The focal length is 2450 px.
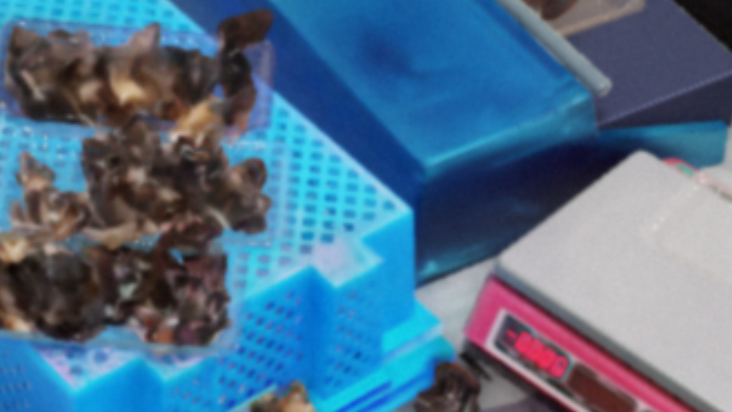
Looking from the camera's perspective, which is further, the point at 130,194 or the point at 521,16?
the point at 521,16

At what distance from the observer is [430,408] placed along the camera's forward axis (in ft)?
7.073

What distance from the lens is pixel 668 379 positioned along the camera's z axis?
6.840ft

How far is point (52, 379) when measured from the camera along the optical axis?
1942 millimetres

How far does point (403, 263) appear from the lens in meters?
2.149

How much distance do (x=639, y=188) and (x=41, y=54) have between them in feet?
1.834

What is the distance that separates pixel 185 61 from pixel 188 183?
16.1 centimetres

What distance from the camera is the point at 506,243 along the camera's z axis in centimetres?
231.7

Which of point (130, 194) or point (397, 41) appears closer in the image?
point (130, 194)

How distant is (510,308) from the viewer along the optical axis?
2174mm

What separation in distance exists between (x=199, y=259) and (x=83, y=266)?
0.100 metres

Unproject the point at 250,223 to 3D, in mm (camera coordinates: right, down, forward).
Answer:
(-97, 15, 2046)

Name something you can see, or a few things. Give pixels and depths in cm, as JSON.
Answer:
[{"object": "tray", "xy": [715, 241], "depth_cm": 221.0}]

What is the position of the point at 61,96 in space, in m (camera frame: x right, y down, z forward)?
(-0.265, -0.095, 2.116)

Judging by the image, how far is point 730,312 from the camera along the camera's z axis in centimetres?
214.7

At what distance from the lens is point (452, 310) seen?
7.426ft

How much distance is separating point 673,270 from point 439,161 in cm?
22.8
